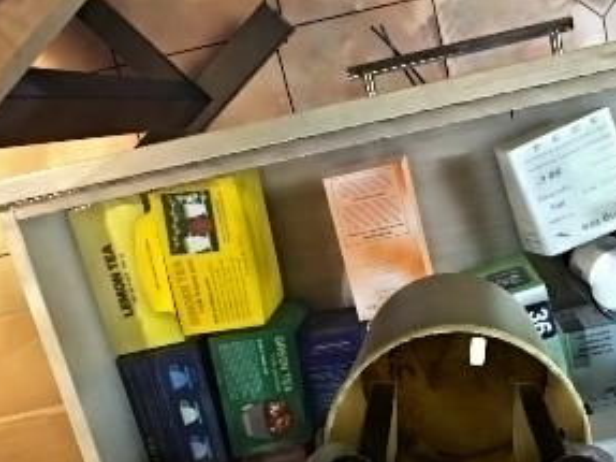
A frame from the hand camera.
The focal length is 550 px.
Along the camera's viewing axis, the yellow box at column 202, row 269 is 51.0cm out.
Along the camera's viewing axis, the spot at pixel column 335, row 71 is 123.2cm out.
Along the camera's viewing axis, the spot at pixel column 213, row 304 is 51.5cm out.
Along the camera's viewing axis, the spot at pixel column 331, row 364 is 52.1cm out.
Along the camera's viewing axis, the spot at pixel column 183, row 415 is 54.7cm out.
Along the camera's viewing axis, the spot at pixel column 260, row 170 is 55.8cm out.
